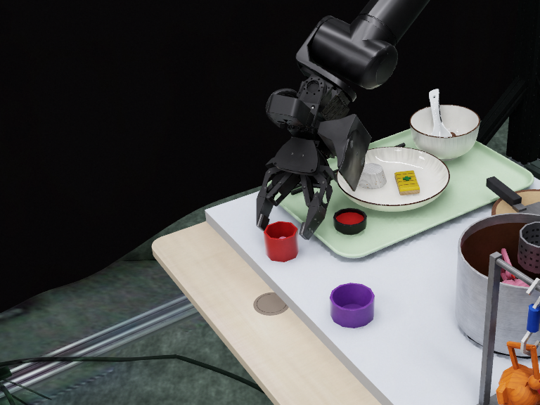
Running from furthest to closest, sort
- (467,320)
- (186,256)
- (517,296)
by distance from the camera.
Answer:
(186,256) > (467,320) > (517,296)

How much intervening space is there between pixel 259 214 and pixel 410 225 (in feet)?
0.768

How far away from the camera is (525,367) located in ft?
3.063

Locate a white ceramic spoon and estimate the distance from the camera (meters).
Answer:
(436, 115), 1.508 meters

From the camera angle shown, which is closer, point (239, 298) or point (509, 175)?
point (239, 298)

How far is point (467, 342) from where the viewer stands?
1.113m

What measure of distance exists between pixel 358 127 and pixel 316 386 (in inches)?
15.78

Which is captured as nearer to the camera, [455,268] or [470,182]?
[455,268]

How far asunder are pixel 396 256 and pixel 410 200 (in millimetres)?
136

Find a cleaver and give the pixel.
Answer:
[500,188]

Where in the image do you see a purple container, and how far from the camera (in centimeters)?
[347,298], 118.6 centimeters

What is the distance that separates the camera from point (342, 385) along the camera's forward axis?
1093 mm

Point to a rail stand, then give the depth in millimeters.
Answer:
(484,394), 996 millimeters

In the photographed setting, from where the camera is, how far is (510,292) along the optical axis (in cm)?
102.7

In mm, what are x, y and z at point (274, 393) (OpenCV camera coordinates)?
(6, 238, 1090)

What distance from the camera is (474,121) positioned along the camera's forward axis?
1487 millimetres

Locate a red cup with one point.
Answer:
(278, 245)

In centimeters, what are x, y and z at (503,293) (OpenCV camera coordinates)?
(27.6, 10.7, 103.2)

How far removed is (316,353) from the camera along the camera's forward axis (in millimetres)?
1147

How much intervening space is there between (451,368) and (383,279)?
7.71 inches

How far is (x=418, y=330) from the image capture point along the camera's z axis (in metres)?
1.139

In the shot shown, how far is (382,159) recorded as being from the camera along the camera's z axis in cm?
147.7
